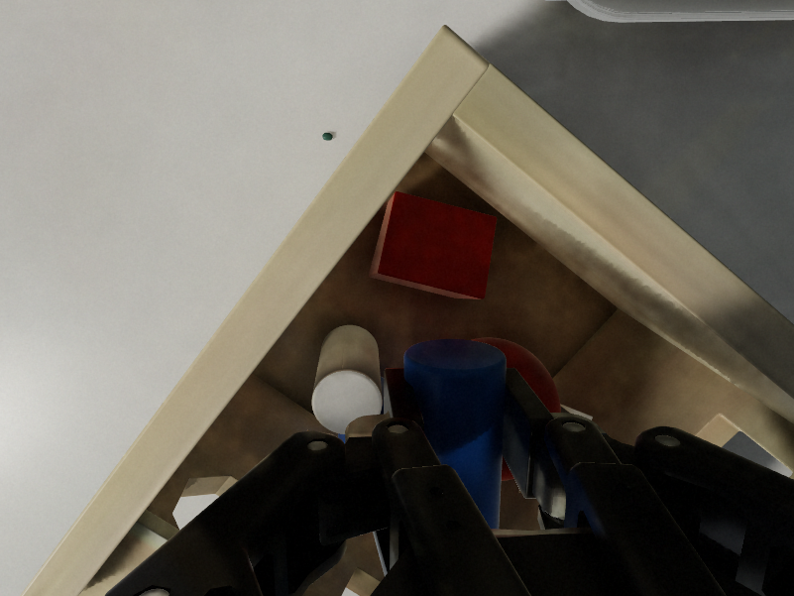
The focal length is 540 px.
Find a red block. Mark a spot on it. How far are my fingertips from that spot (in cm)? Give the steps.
Where the fingertips would meet: at (448, 399), depth: about 17.1 cm
Red block: at (450, 263), depth: about 19.3 cm
Ahead = object depth - fingertip depth = 19.3 - 17.1 = 2.2 cm
Right of the fingertips: about 0.5 cm
Down from the fingertips: about -4.4 cm
Straight-line distance = sqrt(ahead^2 + right^2 + down^2) = sqrt(2.2^2 + 0.5^2 + (-4.4)^2) = 4.9 cm
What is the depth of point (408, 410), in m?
0.14
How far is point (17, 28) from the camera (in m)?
0.21
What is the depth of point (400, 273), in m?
0.19
